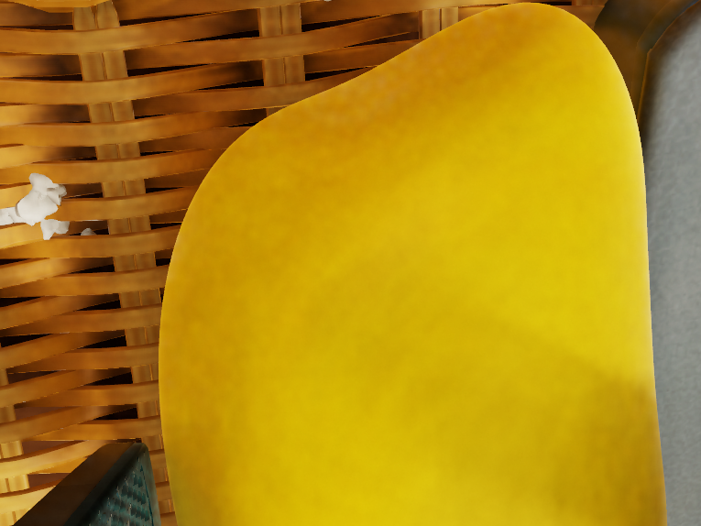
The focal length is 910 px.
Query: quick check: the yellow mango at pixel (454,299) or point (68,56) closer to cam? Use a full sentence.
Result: From the camera's viewpoint, the closer of the yellow mango at pixel (454,299) and point (68,56) is the yellow mango at pixel (454,299).
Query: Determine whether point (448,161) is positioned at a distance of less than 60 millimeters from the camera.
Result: No
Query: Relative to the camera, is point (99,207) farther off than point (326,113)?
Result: Yes
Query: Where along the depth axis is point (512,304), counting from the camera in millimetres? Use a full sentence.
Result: The estimated depth of point (512,304) from the camera is 86 millimeters.
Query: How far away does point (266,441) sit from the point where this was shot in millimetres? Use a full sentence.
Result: Point (266,441) is at a depth of 90 millimeters.
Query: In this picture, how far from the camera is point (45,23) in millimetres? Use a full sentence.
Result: Along the camera's viewing axis, point (45,23) is 110 millimeters out.
